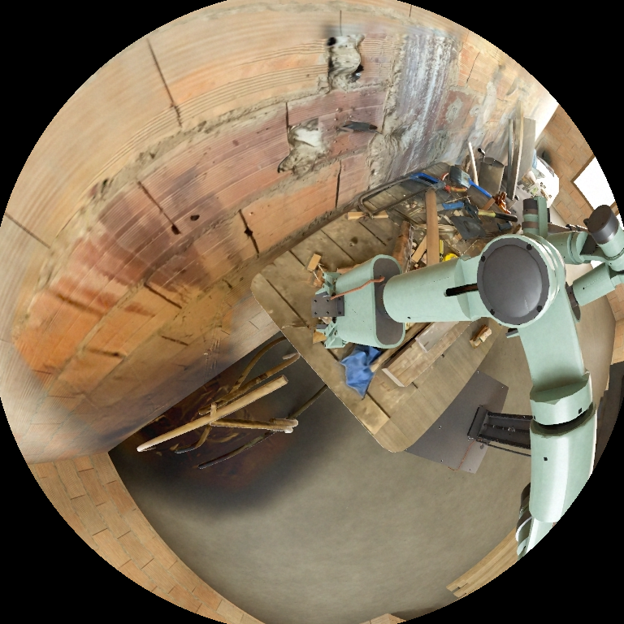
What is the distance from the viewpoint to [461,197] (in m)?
0.666

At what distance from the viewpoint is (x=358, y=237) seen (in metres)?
0.606

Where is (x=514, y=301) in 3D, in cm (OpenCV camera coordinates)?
(11.5, -0.6, 9.0)

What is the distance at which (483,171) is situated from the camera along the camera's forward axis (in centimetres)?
96.3

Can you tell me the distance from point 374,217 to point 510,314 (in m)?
0.599

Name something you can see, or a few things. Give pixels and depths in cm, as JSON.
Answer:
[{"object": "wide brown slat", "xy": [430, 196], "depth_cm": 64.5}, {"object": "weathered board", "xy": [414, 361], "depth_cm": 45.2}]

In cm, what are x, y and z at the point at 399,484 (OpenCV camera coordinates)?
(57.2, 113.1, 107.3)

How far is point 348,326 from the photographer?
0.271 meters

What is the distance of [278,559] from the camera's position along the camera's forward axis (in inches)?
34.89

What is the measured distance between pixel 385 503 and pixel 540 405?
156.8 centimetres

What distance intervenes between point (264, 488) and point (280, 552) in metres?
0.627

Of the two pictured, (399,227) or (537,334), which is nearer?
(537,334)

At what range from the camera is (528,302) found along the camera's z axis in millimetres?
81

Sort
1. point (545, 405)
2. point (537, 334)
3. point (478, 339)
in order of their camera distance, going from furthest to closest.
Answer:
1. point (478, 339)
2. point (537, 334)
3. point (545, 405)

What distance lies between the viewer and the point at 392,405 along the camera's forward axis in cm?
46.9

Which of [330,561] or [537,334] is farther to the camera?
[330,561]

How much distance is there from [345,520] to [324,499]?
243mm

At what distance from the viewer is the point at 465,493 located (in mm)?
983
